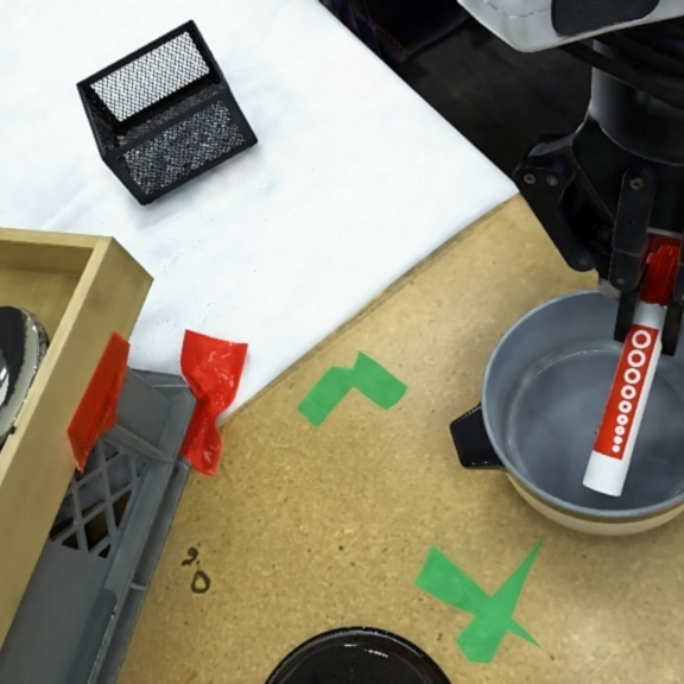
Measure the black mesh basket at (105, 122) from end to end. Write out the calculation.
True size ≈ 11.6 cm
Edge pixels: (128, 54), (196, 176)
Size in pixels = √((196 − 128)² + (176 − 54)²) = 140 px
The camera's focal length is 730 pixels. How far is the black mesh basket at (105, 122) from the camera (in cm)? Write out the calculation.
Depth = focal length × true size ÷ size in pixels = 730 × 11.6 ÷ 140 = 60.5 cm
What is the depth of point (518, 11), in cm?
18.5
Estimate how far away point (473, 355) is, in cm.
46.6
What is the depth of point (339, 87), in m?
0.61
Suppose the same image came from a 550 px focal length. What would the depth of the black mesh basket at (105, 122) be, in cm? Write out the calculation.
Depth = focal length × true size ÷ size in pixels = 550 × 11.6 ÷ 140 = 45.6 cm
